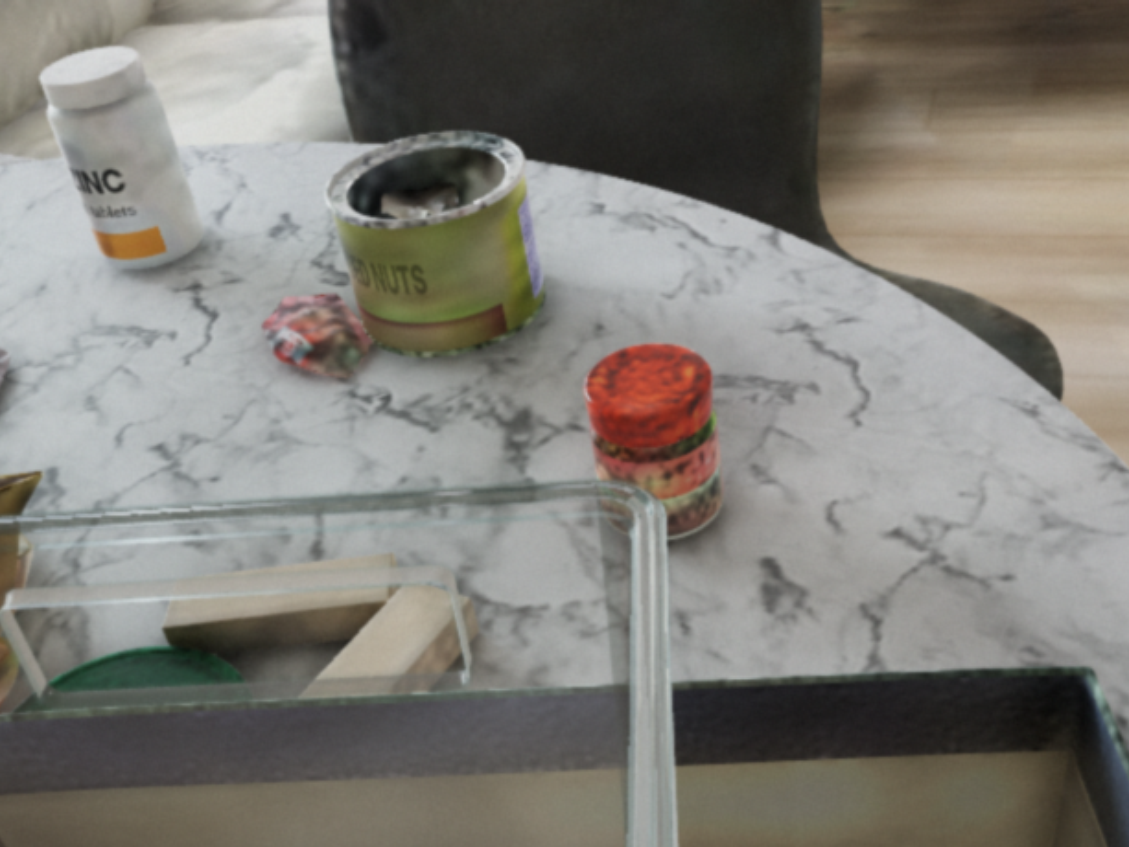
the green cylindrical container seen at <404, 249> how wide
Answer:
8.1 centimeters
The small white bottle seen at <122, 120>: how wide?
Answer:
5.3 centimeters
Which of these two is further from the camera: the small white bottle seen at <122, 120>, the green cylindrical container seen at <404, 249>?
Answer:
the small white bottle
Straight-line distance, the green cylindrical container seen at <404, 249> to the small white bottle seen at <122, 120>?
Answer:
18.6 centimeters
